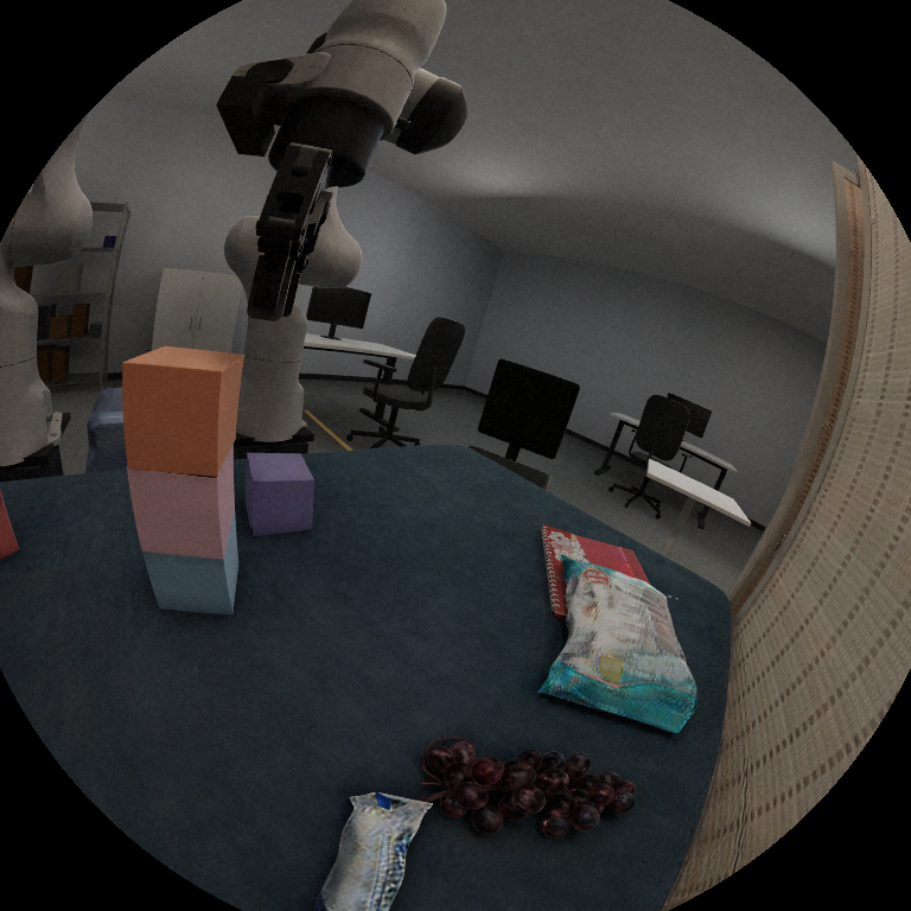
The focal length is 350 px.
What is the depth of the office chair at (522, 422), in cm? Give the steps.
Real size ≈ 42.5 cm
Edges: (483, 409), (563, 437)
Size in the image = √((563 - 483)² + (437 - 409)²) = 85 px
Depth = focal length × real size / size in the image = 350 × 42.5 / 85 = 175.0 cm
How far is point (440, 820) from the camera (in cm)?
12.9
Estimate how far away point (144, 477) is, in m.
0.16
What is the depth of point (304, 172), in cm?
12.6
